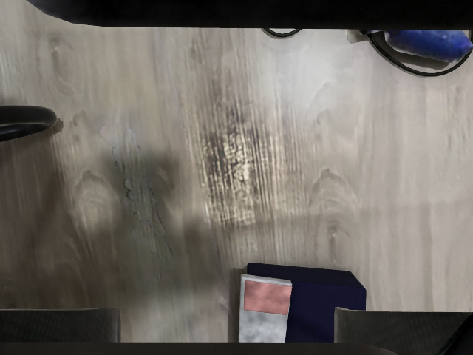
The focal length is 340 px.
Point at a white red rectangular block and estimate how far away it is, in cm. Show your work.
Position in the image: (269, 295)
Endpoints: (239, 308), (288, 310)
Size in the image = √((288 - 239)² + (310 - 308)²) = 49 px
Real size ≈ 4.9 cm
Distance = focal length · real size / size in the image = 340 · 4.9 / 49 = 34.0 cm
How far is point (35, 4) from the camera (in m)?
0.02
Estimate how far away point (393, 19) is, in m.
0.02
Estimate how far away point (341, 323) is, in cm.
8.8
